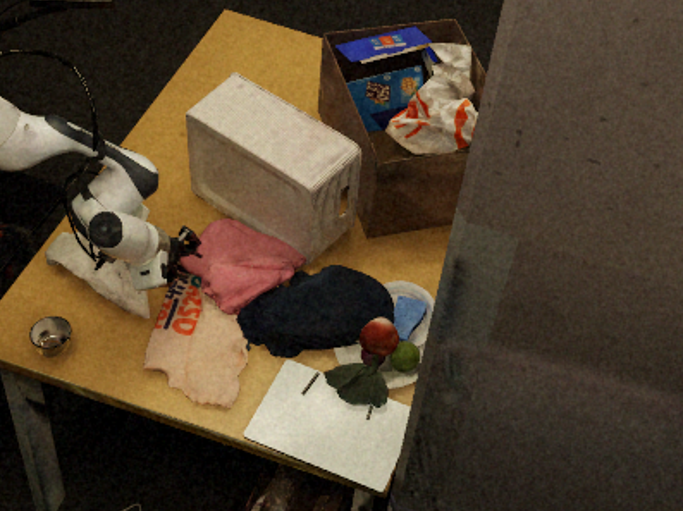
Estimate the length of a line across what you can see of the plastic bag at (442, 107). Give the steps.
Real size: about 28.4 cm
Edge pixels: (418, 154), (471, 53)
Apparent size = sqrt((471 - 418)^2 + (154 - 53)^2) = 114 px
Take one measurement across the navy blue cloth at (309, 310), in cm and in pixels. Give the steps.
Real size: about 33.3 cm
Edge pixels: (239, 325), (390, 294)
Apparent size = sqrt((390 - 239)^2 + (325 - 294)^2) = 154 px
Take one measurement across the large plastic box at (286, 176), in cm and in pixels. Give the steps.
Real size: about 46.2 cm
Edge pixels: (186, 112), (355, 220)
Apparent size = sqrt((355 - 186)^2 + (220 - 112)^2) = 201 px
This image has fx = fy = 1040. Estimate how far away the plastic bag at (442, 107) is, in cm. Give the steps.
Distance = focal length * real size / apparent size = 1040 * 28.4 / 114 = 259.1 cm
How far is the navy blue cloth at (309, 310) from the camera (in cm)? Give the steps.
Distance = focal length * real size / apparent size = 1040 * 33.3 / 154 = 224.9 cm
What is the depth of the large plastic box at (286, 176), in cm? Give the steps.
Distance = focal length * real size / apparent size = 1040 * 46.2 / 201 = 239.0 cm
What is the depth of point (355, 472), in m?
2.054
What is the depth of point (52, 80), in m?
3.760
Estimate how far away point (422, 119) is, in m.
2.607
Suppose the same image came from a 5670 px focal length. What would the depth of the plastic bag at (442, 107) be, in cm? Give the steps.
Distance = focal length * real size / apparent size = 5670 * 28.4 / 114 = 1412.5 cm
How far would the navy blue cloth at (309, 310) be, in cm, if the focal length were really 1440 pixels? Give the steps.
Distance = focal length * real size / apparent size = 1440 * 33.3 / 154 = 311.4 cm
